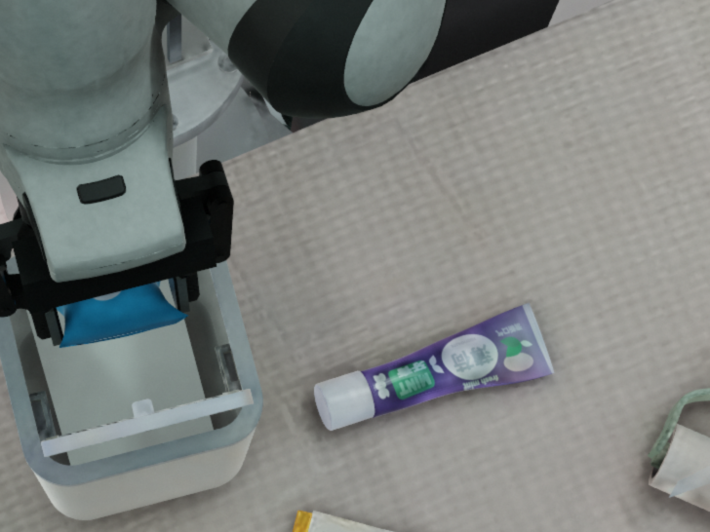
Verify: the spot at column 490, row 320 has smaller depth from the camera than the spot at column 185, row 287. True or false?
false
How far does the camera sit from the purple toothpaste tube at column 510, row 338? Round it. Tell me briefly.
5 feet, roughly.
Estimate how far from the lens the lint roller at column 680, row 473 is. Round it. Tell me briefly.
Close to 4 feet.
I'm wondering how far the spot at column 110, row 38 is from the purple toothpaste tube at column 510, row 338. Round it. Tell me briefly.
About 2 feet, straight-line.
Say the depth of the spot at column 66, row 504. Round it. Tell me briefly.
The spot at column 66, row 504 sits about 4 feet away.
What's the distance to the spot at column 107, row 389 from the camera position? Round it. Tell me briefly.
That's 4 feet.
